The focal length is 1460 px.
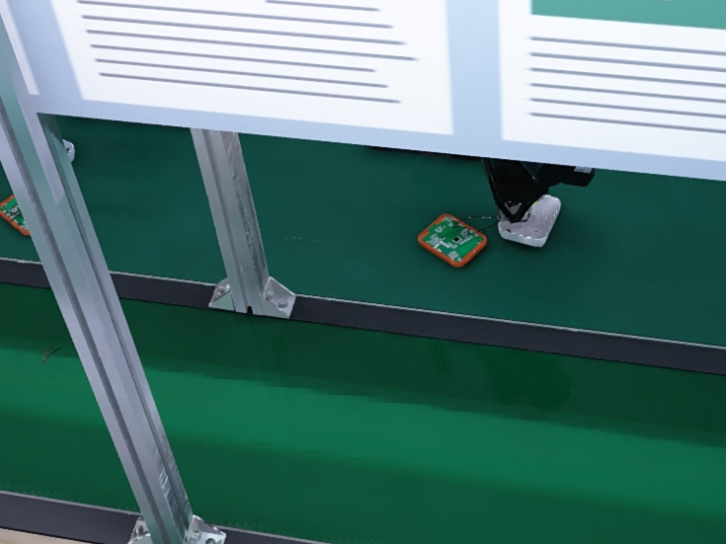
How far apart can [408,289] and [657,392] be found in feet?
1.142

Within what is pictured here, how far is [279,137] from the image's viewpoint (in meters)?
2.109

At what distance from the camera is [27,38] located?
1.101 metres

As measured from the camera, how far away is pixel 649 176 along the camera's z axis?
6.543 ft

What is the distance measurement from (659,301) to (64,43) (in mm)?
990

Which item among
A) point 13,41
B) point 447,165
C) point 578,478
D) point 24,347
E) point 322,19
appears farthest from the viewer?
point 447,165

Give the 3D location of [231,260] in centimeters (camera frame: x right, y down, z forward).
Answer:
(-16.5, -1.5, 182.7)

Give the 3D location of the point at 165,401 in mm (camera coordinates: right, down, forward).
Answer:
(-248, 162, 1832)

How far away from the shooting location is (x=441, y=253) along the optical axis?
1929 mm

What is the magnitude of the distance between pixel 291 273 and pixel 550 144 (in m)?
0.913

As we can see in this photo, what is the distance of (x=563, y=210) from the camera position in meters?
1.968

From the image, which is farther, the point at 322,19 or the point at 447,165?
the point at 447,165

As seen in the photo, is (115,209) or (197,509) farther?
(115,209)

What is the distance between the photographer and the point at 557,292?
6.164ft

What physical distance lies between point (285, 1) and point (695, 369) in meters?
0.950

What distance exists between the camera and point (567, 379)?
5.898 ft

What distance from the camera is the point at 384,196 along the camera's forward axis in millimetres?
2015
